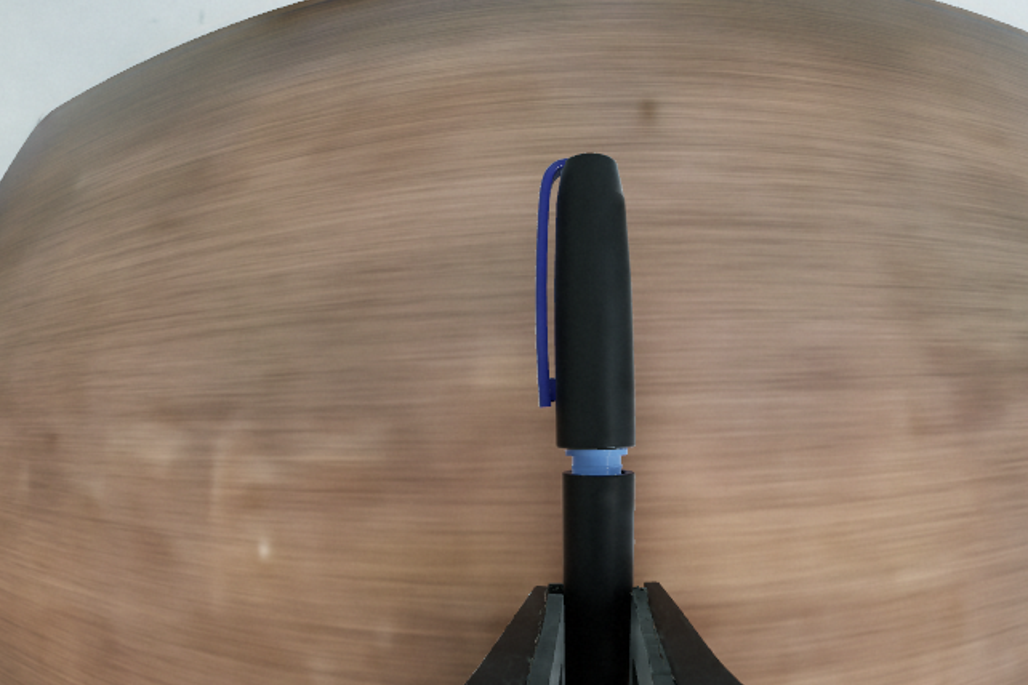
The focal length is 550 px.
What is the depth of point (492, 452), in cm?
13.4
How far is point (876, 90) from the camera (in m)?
0.185
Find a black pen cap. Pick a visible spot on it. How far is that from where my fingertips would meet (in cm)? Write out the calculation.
Where the fingertips would meet: pixel (597, 610), depth ≈ 9.3 cm
Black pen cap: pixel (598, 408), depth ≈ 8.7 cm
Ahead = object depth - fingertip depth = 8.7 - 9.3 = -0.6 cm
Right of the fingertips ≈ 0.0 cm
Down from the fingertips ≈ -3.6 cm
Total distance = sqrt(ahead^2 + right^2 + down^2) = sqrt((-0.6)^2 + 0.0^2 + (-3.6)^2) = 3.6 cm
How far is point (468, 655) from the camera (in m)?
0.115
